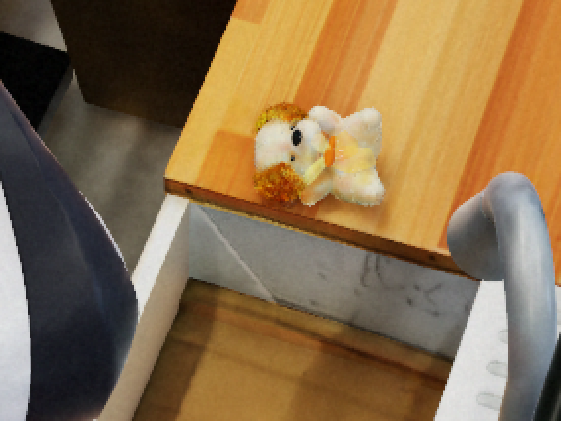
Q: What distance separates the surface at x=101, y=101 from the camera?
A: roughly 224cm
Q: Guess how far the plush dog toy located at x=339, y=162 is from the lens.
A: roughly 148cm
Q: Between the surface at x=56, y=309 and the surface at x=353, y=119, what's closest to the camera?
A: the surface at x=56, y=309
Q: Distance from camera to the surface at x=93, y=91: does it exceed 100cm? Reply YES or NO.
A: YES
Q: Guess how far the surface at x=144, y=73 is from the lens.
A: roughly 218cm
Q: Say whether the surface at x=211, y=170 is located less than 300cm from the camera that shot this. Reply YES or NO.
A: YES
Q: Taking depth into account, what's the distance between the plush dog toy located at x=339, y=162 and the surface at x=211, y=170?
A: roughly 7cm
